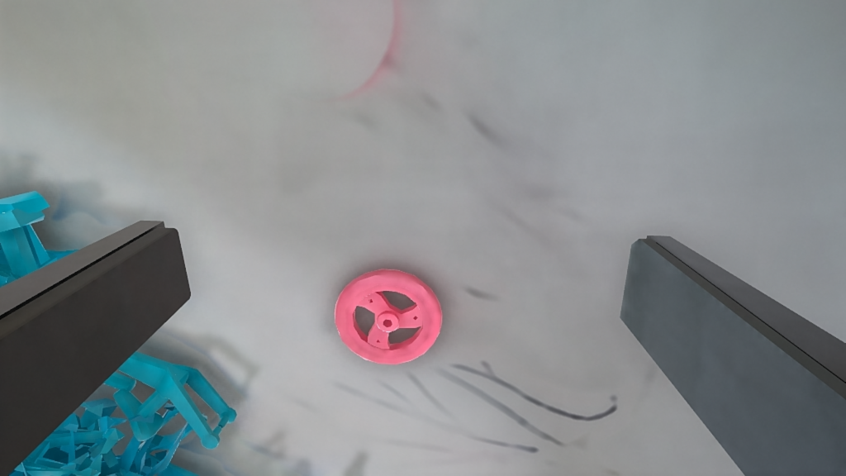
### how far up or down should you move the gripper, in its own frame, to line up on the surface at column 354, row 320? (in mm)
It's 32 mm down in the gripper's frame.

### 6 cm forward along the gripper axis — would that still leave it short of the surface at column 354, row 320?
No

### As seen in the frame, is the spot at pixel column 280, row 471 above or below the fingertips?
In the frame, the spot at pixel column 280, row 471 is below the fingertips.

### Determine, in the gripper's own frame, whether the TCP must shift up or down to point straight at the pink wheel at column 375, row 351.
Go down.

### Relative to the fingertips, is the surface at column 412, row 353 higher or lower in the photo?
In the photo, the surface at column 412, row 353 appears lower than the fingertips.

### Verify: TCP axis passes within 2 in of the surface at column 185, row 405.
No

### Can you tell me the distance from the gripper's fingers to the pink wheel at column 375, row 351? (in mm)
53 mm from the fingertips.

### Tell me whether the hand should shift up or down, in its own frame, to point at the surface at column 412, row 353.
It's down.

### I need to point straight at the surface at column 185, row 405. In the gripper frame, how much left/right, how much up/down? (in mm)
Go 64 mm left and 54 mm down.

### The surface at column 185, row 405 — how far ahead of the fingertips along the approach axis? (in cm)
Looks like 2.2 cm.

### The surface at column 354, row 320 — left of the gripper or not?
Yes

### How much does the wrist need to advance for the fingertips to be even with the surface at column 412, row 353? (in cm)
It's 3.0 cm.

